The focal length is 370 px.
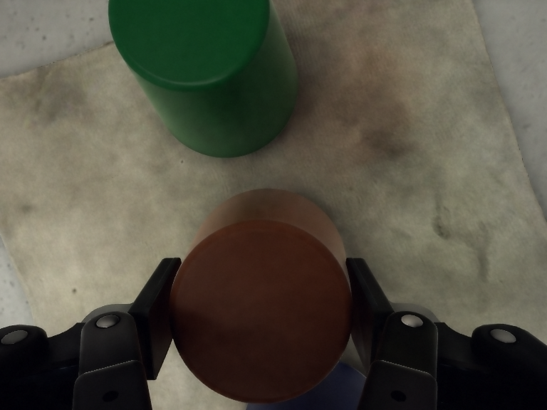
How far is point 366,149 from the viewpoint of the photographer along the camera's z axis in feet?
0.66

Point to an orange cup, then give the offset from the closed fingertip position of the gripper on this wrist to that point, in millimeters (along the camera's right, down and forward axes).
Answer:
(277, 249), offset (4, -15, -34)

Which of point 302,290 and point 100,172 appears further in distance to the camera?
point 100,172

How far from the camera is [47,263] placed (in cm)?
20.5

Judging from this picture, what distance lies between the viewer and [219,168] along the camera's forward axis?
202 millimetres

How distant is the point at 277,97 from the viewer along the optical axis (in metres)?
0.16

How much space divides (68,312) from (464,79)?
0.822 ft

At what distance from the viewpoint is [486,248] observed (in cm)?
20.2

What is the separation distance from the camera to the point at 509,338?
0.269 feet

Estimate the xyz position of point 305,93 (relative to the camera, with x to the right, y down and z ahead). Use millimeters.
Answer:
(17, -61, 204)

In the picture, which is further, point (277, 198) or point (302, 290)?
point (277, 198)

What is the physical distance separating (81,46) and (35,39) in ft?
0.09

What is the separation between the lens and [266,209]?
12.4cm

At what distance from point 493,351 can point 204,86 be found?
0.11 meters

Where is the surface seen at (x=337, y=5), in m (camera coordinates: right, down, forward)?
(0.035, -0.109, 0.203)

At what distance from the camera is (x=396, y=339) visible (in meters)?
0.08

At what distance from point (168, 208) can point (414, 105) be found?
145mm
